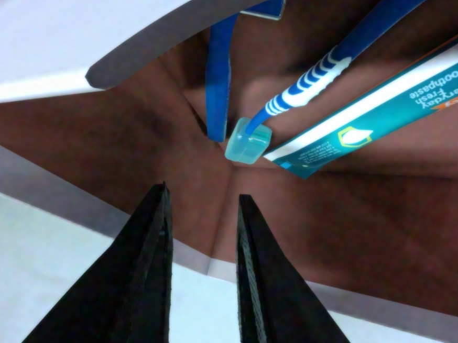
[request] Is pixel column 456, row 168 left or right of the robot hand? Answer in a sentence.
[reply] Pretty sure it's right.
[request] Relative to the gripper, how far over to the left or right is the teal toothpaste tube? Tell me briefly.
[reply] Estimate: 8.0 cm right.
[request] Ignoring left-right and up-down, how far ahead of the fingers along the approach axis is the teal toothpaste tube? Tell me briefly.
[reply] Something like 2.3 cm.
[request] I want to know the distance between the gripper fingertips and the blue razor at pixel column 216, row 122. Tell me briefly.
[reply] 6.4 cm from the fingertips.
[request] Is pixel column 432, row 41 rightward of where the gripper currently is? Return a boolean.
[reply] True
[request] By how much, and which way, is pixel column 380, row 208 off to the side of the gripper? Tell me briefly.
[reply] Roughly 11.1 cm right.
